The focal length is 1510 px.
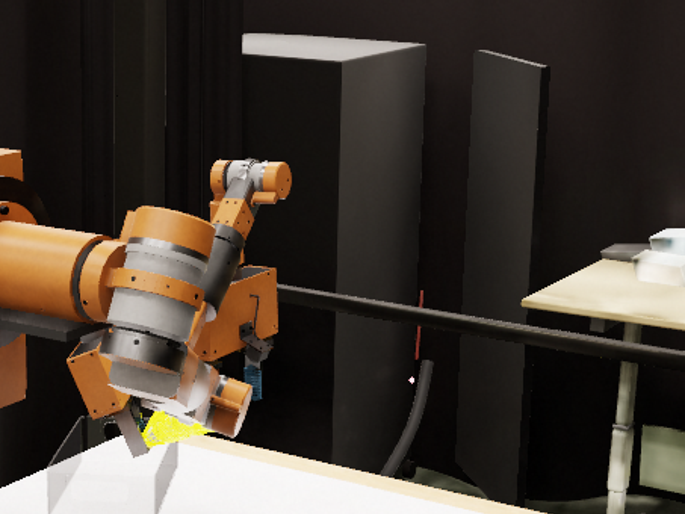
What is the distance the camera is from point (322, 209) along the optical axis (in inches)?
132.74

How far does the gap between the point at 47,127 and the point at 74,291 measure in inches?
83.35

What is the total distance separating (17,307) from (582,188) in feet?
8.244

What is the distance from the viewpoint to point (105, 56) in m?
3.438

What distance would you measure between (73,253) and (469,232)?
259.8cm

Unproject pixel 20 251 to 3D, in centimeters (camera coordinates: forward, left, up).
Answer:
(136.7, 29.3, 0.5)

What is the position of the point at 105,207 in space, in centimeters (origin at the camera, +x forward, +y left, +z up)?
(351.6, 55.4, 11.5)

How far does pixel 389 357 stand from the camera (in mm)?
3809

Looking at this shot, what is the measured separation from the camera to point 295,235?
3.418 metres

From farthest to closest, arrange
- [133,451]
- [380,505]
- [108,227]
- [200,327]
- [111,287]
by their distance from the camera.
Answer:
[108,227] > [380,505] > [133,451] > [200,327] > [111,287]

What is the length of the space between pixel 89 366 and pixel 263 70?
153.7cm

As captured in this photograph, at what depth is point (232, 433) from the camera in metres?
1.682

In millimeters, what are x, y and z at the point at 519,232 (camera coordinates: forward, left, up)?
(3535, -411, 58)

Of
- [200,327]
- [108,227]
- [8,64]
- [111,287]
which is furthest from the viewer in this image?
[108,227]

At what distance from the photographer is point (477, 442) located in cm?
386.2

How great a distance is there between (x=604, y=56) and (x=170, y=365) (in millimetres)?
2553

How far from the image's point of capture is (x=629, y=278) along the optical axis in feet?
11.192

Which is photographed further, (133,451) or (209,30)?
(209,30)

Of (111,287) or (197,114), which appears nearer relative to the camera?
(111,287)

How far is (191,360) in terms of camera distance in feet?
4.614

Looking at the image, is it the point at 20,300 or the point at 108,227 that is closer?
the point at 20,300

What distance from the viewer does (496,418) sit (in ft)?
12.192

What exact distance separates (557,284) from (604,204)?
1.649 feet
